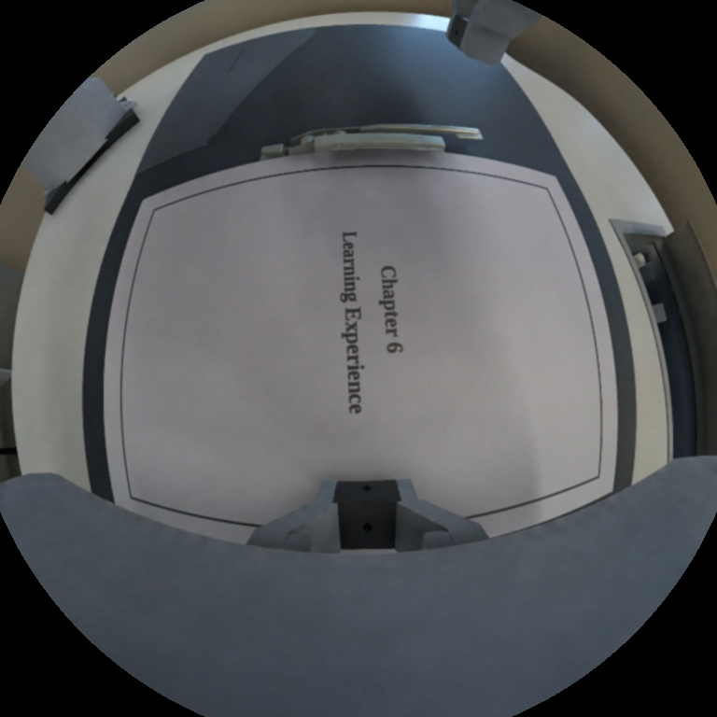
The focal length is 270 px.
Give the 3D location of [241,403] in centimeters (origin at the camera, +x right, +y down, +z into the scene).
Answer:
(-5.0, 1.9, 10.6)

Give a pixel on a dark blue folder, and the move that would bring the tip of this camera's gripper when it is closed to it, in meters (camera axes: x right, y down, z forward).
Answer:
[242, 92], offset (-0.103, -0.277, 0.049)

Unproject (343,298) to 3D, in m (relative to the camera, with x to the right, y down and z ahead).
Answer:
(-0.006, -0.025, 0.111)

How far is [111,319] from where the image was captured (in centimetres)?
11.3

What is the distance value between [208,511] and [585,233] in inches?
10.68

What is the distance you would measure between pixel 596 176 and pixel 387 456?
0.286 metres

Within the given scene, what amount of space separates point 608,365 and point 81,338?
33.6 centimetres

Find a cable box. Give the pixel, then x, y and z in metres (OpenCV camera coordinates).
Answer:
[649, 278], at (0.332, -0.091, 0.166)

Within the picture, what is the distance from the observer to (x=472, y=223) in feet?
0.382

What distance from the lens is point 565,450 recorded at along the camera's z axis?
0.327ft

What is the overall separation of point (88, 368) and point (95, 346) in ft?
0.052

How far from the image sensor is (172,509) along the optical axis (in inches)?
3.87

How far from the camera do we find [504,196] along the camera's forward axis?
12.0 cm

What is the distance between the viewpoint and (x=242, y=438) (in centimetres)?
10.4

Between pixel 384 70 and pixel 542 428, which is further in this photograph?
pixel 384 70

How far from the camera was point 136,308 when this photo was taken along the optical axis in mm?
114

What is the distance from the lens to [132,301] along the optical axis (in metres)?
0.114

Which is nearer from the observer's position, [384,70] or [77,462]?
[77,462]
